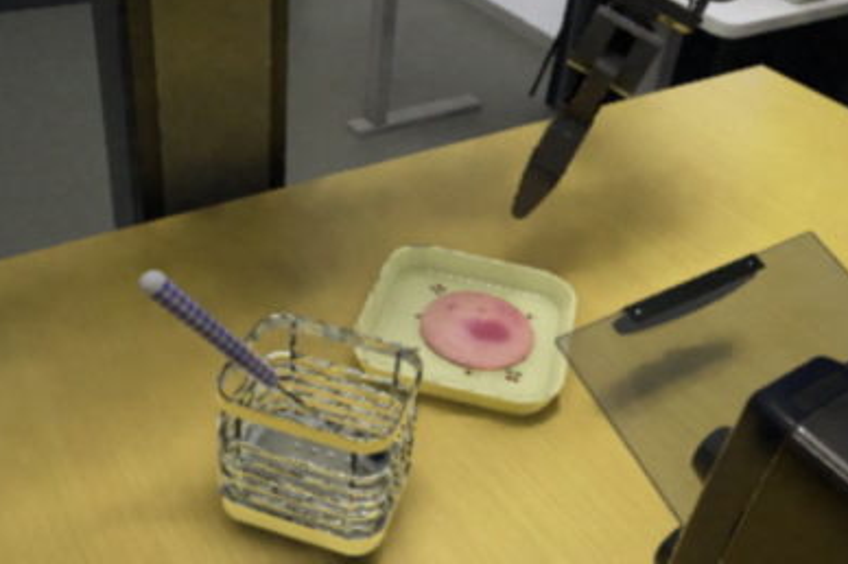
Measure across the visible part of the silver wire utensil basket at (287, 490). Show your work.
Real size ~ 11.8 cm
Edges: (282, 532), (340, 328)
Size in the image = sqrt((340 - 282)**2 + (532 - 328)**2) = 212 px
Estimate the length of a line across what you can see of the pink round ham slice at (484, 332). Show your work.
Real size ~ 8.9 cm
Edges: (420, 321), (535, 341)
Size in the image = sqrt((535 - 420)**2 + (341 - 321)**2) = 117 px
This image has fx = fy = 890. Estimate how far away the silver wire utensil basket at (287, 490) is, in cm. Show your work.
Depth = focal length * real size / size in the image = 890 * 11.8 / 212 = 49.5 cm
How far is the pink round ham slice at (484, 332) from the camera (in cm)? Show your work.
Depth = focal length * real size / size in the image = 890 * 8.9 / 117 = 67.7 cm
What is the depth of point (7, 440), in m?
0.55
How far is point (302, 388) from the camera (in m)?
0.62
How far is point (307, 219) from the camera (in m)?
0.78
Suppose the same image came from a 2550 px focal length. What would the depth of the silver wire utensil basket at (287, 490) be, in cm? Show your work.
Depth = focal length * real size / size in the image = 2550 * 11.8 / 212 = 141.9 cm
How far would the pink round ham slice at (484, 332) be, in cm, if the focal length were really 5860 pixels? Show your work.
Depth = focal length * real size / size in the image = 5860 * 8.9 / 117 = 445.8 cm
